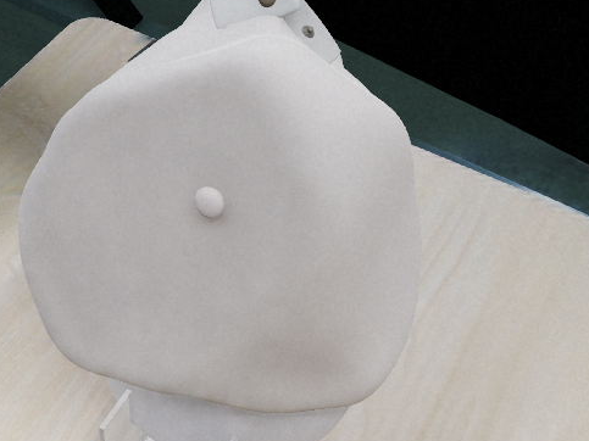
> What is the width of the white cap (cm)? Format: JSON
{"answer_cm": 19.4}
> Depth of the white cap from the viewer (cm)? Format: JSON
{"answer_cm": 48.5}
